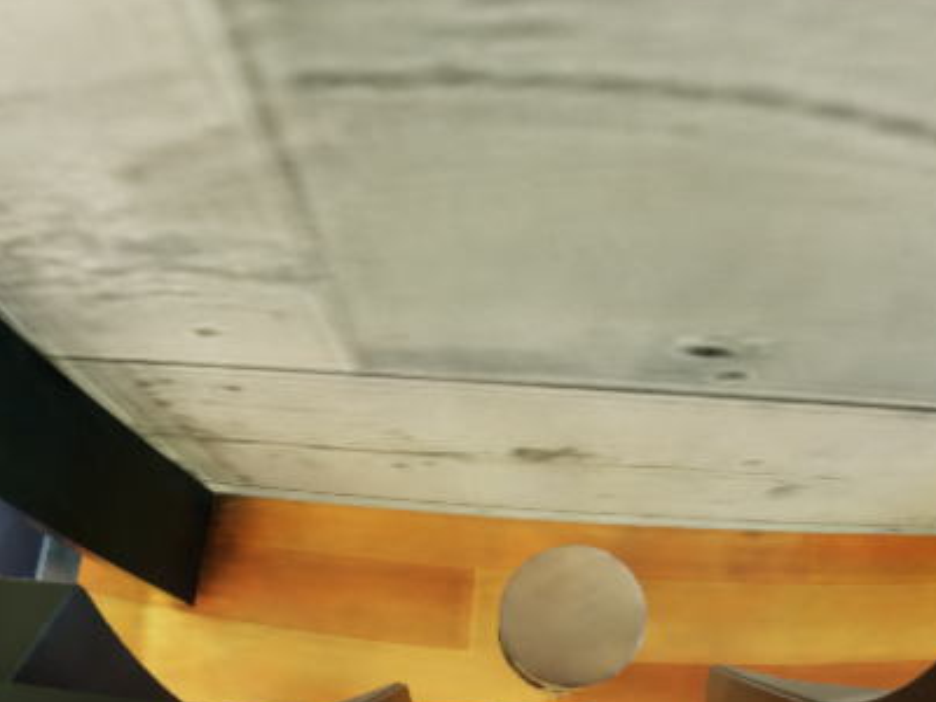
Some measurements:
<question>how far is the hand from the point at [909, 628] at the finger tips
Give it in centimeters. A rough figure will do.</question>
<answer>17 centimeters</answer>
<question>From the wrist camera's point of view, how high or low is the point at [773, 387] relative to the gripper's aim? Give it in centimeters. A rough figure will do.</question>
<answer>6 centimeters up</answer>
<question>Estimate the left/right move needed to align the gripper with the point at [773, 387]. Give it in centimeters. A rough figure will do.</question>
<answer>5 centimeters right</answer>
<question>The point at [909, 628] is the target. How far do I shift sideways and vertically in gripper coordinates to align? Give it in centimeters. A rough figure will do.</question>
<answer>14 centimeters right, 7 centimeters down</answer>
